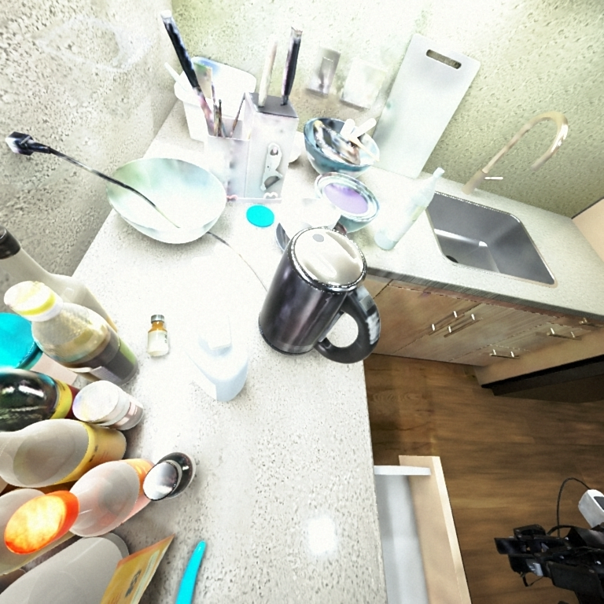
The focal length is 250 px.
What's the depth to the pale bottle located at (x=386, y=233)? Answer in inches. Format: JSON
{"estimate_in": 29.1}
Compare the depth of the cabinet door located at (x=469, y=339) and the white cutting board located at (x=401, y=127); which is closer to the camera? Format: JSON
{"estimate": "white cutting board"}
What's the camera-distance offset of point (x=454, y=409) beyond point (x=132, y=33)? Answer in inches. Format: JSON
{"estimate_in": 39.2}
